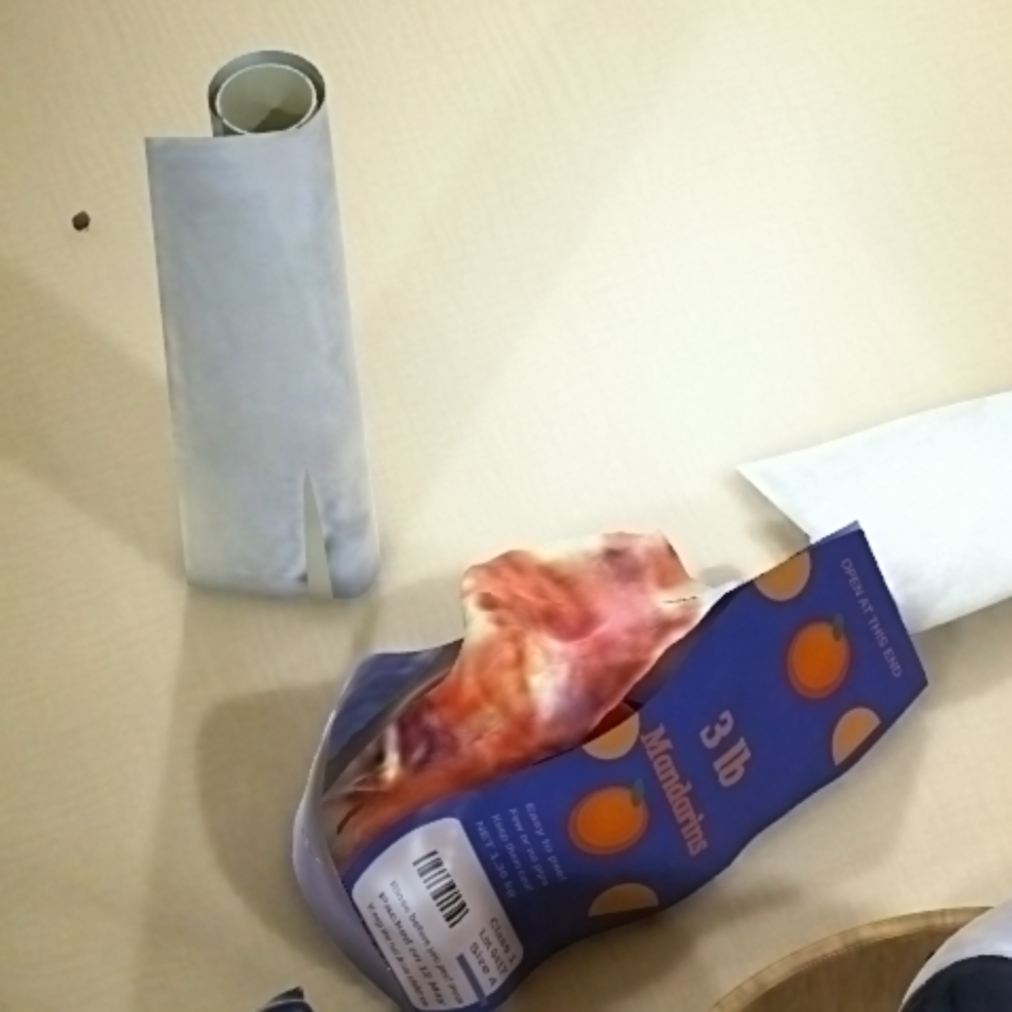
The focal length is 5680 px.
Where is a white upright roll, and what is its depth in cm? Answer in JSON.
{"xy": [226, 374], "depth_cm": 224.6}
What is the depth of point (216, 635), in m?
2.345
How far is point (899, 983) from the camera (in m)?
2.105
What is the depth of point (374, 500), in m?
2.390
